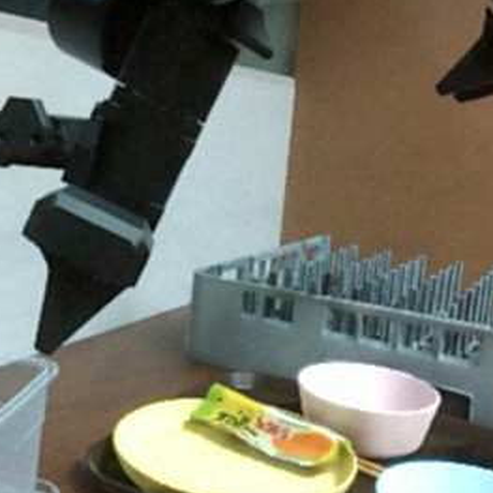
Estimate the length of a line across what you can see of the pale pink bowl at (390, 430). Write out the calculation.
Real span ≈ 10.6 cm
Opposite edges: (303, 410), (434, 410)
Apparent span = 434 - 303 = 131 px
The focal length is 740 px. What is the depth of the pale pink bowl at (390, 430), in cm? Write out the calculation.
Distance from the camera = focal length × real span / apparent span = 740 × 10.6 / 131 = 59.9 cm
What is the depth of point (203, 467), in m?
0.58
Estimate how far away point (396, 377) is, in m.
0.69
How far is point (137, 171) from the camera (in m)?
0.41
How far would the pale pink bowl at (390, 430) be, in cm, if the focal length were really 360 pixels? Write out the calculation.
Distance from the camera = focal length × real span / apparent span = 360 × 10.6 / 131 = 29.1 cm
